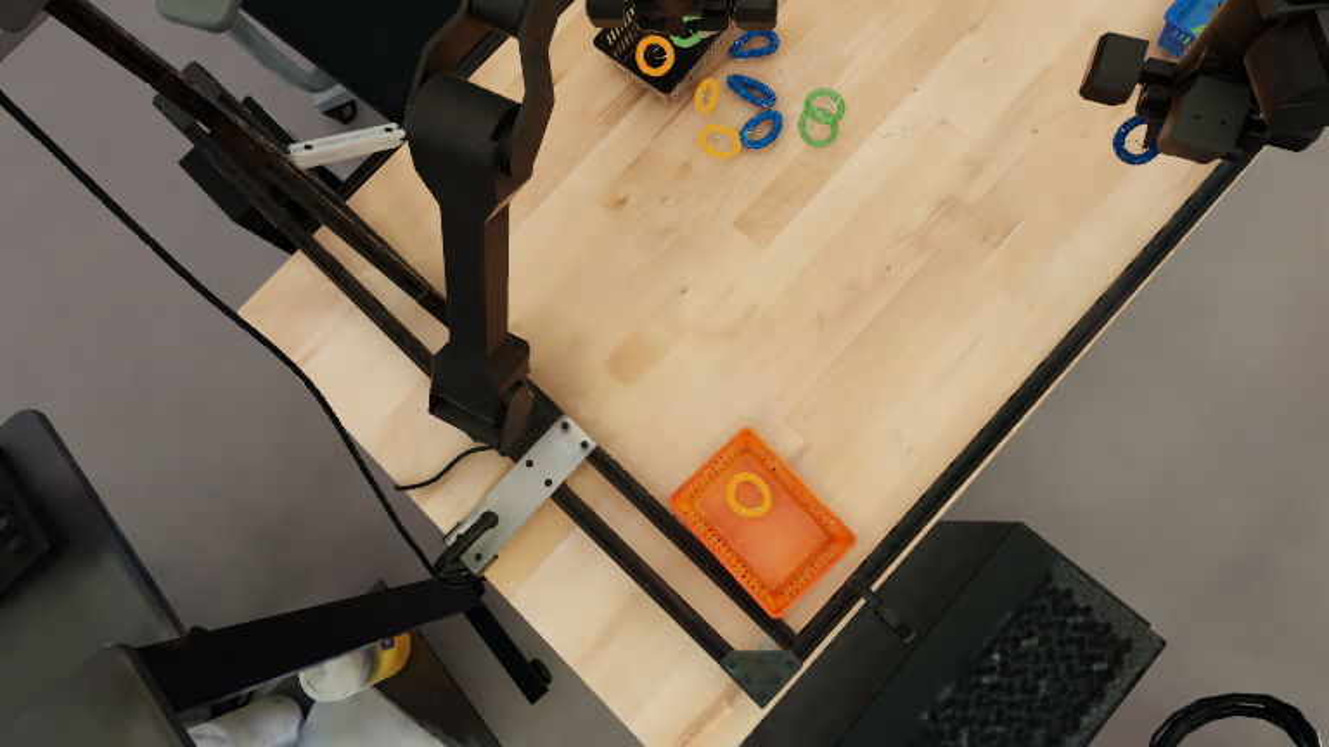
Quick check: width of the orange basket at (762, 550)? Maybe 15.6cm.
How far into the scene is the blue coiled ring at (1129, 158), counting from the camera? The blue coiled ring at (1129, 158) sits about 73.8cm away.
